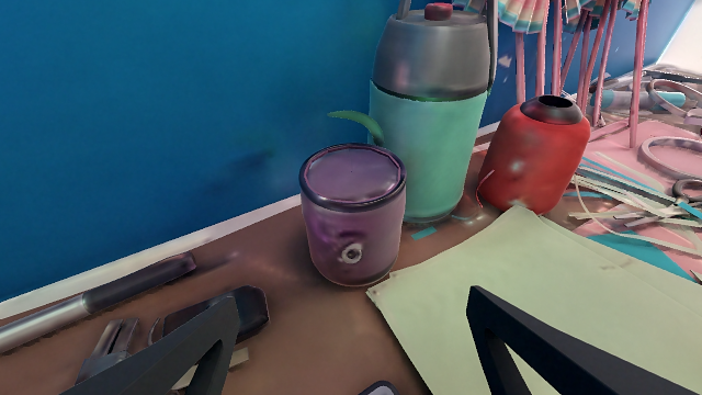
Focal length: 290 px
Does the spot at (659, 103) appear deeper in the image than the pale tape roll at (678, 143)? yes
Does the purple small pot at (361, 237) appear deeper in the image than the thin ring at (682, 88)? no
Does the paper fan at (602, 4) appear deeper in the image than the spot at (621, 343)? yes
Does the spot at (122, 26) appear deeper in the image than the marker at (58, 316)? no
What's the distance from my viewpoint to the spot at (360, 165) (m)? 0.193 m
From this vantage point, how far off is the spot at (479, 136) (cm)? 37.9 cm
